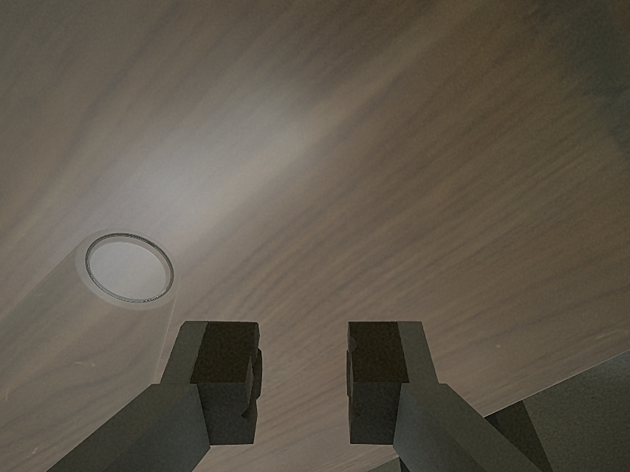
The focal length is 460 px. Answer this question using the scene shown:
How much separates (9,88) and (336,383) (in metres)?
0.222

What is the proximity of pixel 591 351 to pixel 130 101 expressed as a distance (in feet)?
0.900

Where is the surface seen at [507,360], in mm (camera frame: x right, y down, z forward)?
(113, 73, 266)

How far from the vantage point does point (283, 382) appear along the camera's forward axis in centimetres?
27.9

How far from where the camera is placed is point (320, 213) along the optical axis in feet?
0.704

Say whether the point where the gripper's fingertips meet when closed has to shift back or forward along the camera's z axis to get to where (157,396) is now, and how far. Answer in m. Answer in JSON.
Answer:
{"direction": "back", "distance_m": 0.023}

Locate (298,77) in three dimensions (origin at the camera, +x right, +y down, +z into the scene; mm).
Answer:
(-7, -63, 181)

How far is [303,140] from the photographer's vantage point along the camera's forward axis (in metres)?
0.195

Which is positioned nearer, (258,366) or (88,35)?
(258,366)

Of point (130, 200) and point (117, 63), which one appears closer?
point (117, 63)

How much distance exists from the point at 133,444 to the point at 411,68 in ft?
0.526

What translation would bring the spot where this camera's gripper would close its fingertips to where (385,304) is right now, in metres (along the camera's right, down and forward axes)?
(0.040, 0.015, 0.146)

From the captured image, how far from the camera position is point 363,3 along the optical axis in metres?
0.166

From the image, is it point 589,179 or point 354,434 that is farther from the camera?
point 589,179

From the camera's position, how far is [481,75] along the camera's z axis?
0.179 meters

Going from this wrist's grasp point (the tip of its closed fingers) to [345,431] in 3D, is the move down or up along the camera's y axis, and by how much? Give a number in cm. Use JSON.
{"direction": "down", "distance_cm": 10.9}

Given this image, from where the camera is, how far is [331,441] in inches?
12.26

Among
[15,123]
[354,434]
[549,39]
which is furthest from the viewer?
[15,123]

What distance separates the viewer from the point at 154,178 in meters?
0.206

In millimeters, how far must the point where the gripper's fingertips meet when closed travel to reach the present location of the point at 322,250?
129

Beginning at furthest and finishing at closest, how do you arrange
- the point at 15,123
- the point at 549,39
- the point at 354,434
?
the point at 15,123, the point at 549,39, the point at 354,434

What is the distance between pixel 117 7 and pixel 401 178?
0.426ft

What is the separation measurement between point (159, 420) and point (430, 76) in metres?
0.158

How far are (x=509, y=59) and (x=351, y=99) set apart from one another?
0.062m

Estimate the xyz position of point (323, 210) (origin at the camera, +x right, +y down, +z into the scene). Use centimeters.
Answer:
(0.4, -1.2, 21.4)

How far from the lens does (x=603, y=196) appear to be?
0.208 m

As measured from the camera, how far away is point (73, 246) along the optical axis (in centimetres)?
22.7
